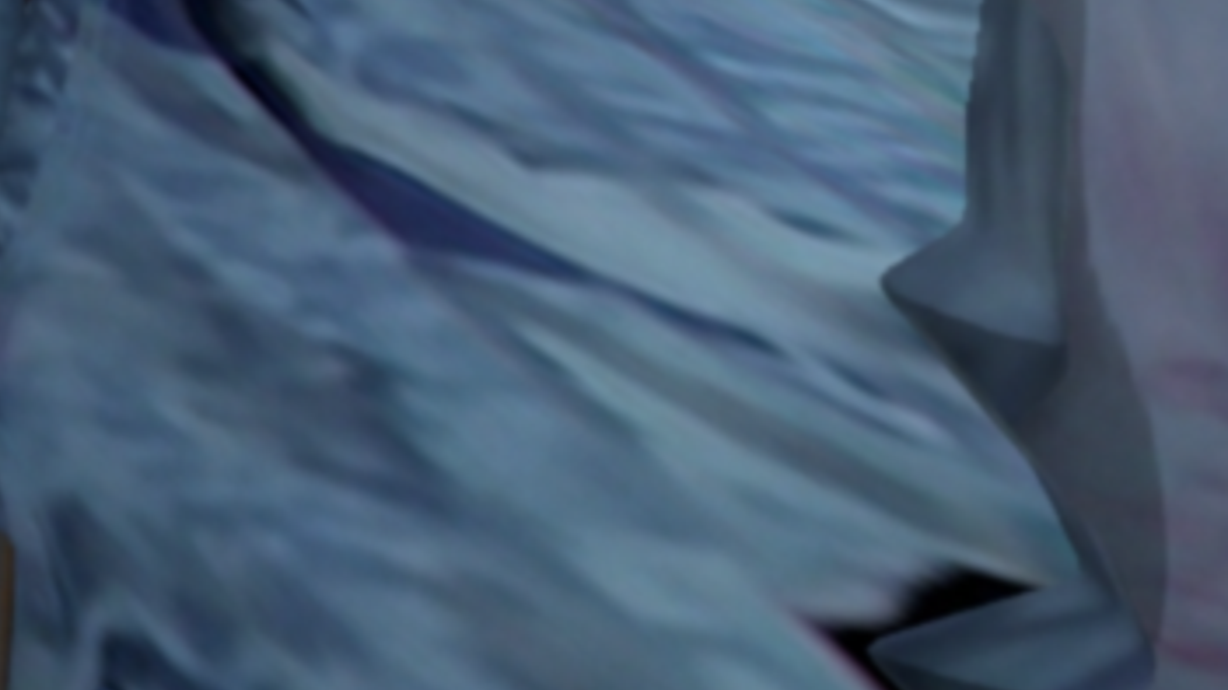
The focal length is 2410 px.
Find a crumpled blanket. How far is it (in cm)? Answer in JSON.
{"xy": [449, 404], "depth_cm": 61.2}
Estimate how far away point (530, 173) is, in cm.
62.7
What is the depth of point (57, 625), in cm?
59.1
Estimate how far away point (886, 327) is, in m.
0.651
